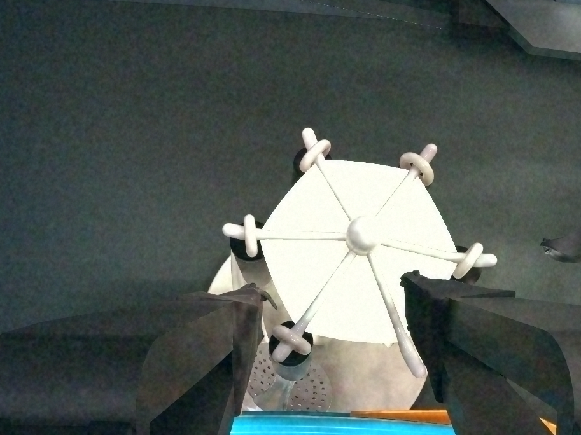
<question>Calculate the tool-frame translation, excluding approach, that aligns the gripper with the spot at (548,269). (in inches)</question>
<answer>Right by 6 in, down by 4 in</answer>
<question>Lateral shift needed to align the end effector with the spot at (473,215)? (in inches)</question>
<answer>Right by 4 in</answer>
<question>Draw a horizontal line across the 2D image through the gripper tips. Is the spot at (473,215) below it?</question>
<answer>Nope</answer>
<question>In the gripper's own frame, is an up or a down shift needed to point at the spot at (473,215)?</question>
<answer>Down</answer>
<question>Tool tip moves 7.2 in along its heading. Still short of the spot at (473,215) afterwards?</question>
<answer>Yep</answer>
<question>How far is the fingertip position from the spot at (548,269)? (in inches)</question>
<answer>Roughly 11 in</answer>
